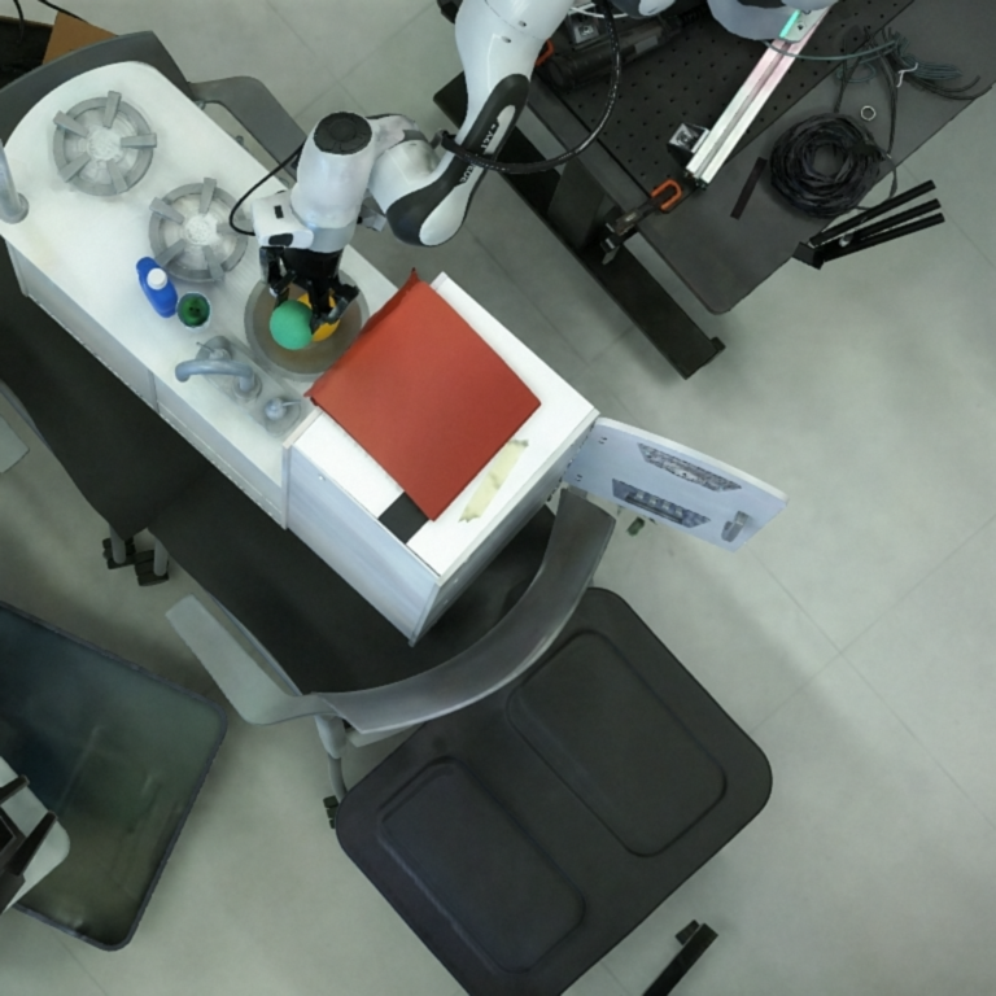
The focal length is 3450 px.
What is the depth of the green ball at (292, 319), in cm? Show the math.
True size ≈ 6.4 cm
Opposite edges: (292, 299), (292, 348)
Size in the image = 348 − 299 = 49 px
Depth = focal length × true size ÷ size in the image = 3450 × 6.4 ÷ 49 = 450.6 cm
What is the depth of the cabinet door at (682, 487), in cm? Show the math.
True size ≈ 25.4 cm
Opposite edges: (581, 445), (767, 523)
Size in the image = √((767 − 581)² + (523 − 445)²) = 202 px
Depth = focal length × true size ÷ size in the image = 3450 × 25.4 ÷ 202 = 433.8 cm
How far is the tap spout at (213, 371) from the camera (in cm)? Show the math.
True size ≈ 10.3 cm
Opposite edges: (176, 366), (254, 377)
Size in the image = √((254 − 176)² + (377 − 366)²) = 79 px
Depth = focal length × true size ÷ size in the image = 3450 × 10.3 ÷ 79 = 449.8 cm
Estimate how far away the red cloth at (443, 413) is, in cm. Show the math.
True size ≈ 22.4 cm
Opposite edges: (359, 332), (491, 460)
Size in the image = √((491 − 359)² + (460 − 332)²) = 184 px
Depth = focal length × true size ÷ size in the image = 3450 × 22.4 ÷ 184 = 420.0 cm
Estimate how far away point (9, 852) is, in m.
4.62
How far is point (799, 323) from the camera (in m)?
5.49
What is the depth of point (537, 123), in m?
5.50
